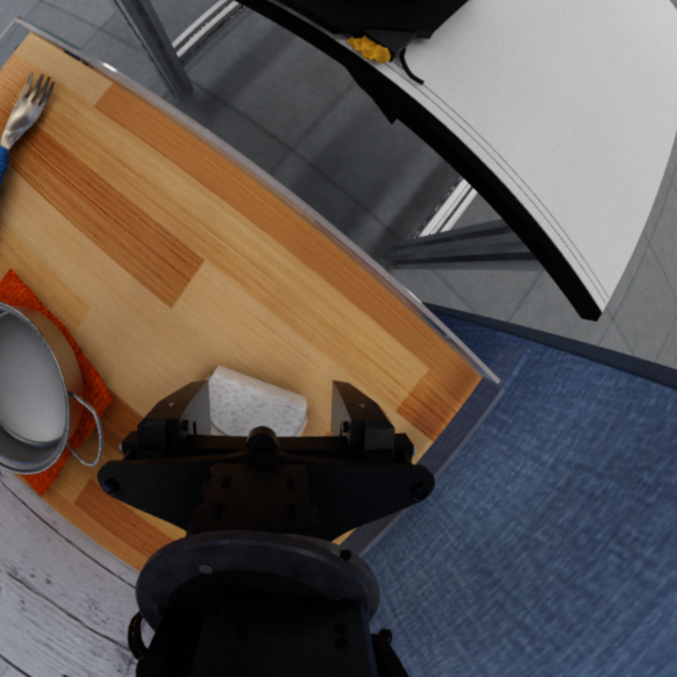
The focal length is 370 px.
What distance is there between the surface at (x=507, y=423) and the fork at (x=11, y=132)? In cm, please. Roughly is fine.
34 cm

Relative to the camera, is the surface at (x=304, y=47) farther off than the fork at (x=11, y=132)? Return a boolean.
True

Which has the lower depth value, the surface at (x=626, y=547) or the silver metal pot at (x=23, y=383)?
The surface at (x=626, y=547)

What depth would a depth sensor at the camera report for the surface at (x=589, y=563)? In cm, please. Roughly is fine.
10 cm

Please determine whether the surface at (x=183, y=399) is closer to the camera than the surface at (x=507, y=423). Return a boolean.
True

